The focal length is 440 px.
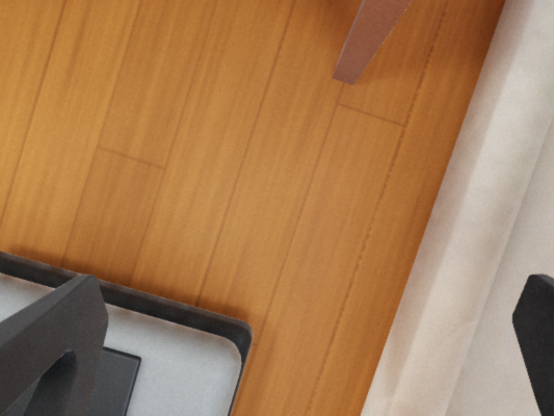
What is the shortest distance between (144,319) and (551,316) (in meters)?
0.64

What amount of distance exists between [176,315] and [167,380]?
0.11 meters

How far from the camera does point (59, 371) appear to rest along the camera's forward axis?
0.270 feet

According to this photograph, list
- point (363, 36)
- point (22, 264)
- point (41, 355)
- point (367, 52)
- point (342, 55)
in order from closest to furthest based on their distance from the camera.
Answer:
point (41, 355), point (363, 36), point (367, 52), point (342, 55), point (22, 264)

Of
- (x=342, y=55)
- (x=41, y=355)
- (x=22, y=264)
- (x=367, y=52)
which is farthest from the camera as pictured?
(x=22, y=264)

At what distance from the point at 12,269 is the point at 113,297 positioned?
0.545 feet

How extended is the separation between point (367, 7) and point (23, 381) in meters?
0.48

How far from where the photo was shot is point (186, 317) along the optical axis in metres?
0.71

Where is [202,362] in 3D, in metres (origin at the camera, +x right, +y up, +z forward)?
(-0.106, -0.218, 0.620)

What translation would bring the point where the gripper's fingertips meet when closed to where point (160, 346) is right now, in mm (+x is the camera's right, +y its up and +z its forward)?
(-172, -178, 527)

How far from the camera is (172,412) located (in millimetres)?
620

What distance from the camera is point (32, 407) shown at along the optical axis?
79mm

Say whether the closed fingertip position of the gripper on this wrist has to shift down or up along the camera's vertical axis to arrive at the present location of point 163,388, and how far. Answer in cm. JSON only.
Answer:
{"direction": "down", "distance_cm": 23.5}

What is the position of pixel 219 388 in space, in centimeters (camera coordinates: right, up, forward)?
(-8.1, -25.6, 62.2)

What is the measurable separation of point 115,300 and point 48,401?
0.67 meters

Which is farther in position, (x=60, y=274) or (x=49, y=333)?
(x=60, y=274)

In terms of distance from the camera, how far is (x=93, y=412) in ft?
2.02

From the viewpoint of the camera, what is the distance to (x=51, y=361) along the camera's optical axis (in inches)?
2.92

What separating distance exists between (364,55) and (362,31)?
0.272 ft

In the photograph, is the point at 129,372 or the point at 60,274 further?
the point at 60,274

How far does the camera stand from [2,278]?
0.66 m

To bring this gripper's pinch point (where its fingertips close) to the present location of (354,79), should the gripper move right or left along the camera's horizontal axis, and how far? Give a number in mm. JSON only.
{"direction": "right", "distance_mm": 126}

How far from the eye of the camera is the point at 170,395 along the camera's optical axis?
0.62 metres

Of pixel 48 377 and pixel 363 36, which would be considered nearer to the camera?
pixel 48 377

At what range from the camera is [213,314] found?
2.413 ft

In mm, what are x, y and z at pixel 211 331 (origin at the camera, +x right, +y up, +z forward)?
(-105, -197, 702)

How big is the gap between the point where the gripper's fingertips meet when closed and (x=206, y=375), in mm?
576
